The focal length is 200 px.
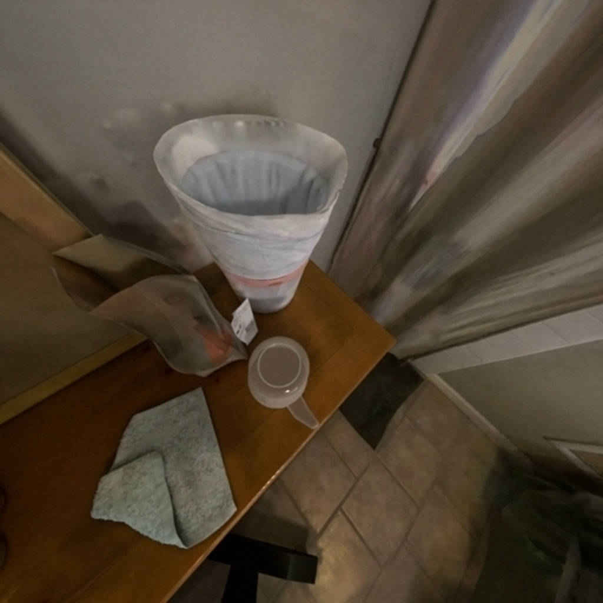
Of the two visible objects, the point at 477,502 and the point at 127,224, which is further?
the point at 477,502

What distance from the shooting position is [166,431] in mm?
362

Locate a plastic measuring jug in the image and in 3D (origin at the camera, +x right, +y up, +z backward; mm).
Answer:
[273,388], at (-45, -140, -312)

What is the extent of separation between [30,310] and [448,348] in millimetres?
1489

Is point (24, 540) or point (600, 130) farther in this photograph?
point (600, 130)

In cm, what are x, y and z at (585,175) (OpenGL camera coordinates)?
(67.1, 29.8, -46.2)

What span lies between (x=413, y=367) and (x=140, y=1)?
1.726 m

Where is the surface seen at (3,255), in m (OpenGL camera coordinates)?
(-0.336, 0.052, -0.221)

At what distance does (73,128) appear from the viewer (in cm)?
25.1

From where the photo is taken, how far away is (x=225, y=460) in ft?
1.173

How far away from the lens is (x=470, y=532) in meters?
1.006

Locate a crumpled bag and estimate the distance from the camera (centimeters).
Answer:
(176, 325), 27.4 centimeters

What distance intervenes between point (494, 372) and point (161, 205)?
1.502 metres

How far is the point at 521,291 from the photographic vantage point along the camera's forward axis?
65.8 centimetres

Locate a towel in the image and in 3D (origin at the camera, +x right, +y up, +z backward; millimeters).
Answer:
(150, 490), at (-243, -303, -314)

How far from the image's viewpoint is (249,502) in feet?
1.098

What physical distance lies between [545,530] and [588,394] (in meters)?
0.651

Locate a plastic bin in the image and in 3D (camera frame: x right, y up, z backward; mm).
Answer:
(262,304), at (-88, -7, -447)

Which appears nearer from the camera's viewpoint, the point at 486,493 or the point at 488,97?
the point at 488,97

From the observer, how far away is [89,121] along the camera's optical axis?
0.839 ft

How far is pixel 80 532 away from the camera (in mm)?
297
